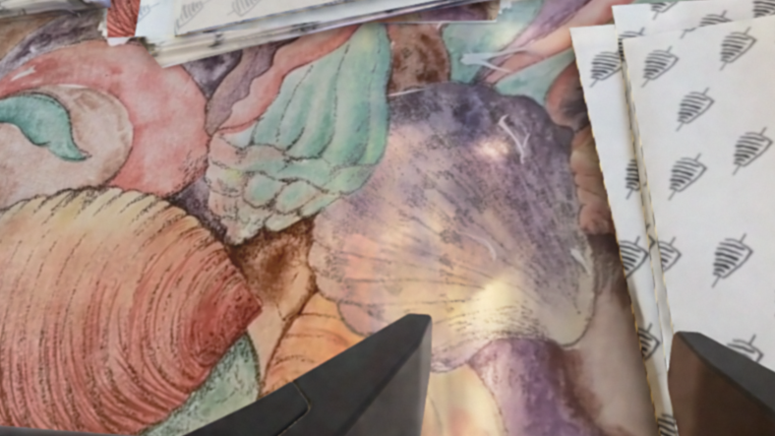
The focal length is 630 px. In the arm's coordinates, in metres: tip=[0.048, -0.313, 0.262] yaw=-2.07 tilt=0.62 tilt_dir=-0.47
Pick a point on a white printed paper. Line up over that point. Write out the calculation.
White printed paper: pixel (692, 98)
Spot straight below the gripper: (516, 404)
Gap right in the picture: about 0.092 m
Gap up in the picture: about 0.166 m
Picture right, in the arm's axes = (cos(yaw), sin(yaw)) = (cos(-2.07), sin(-2.07)) = (-0.479, -0.878)
Picture up, in the arm's axes = (-sin(yaw), cos(yaw)) = (0.878, -0.479)
Move = gap right * picture right + gap up * picture up = 0.092 * (-0.479, -0.878) + 0.166 * (0.878, -0.479) = (0.102, -0.160) m
New position = tip + move = (0.048, -0.313) + (0.102, -0.160) = (0.150, -0.473) m
Length of the move = sqrt(0.102^2 + (-0.160)^2) = 0.190 m
Lined up already (within 0.02 m)? 0.190 >= 0.02, so no
